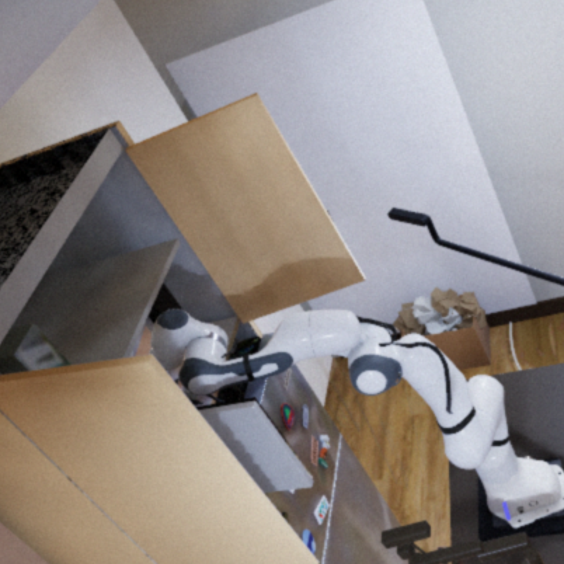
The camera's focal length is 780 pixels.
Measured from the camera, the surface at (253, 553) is 1.66 m away.
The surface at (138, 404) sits 1.38 m from the camera.
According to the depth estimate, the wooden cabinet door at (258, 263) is 2.26 m from the camera.
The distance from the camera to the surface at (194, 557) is 1.75 m.
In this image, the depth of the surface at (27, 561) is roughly 1.79 m.
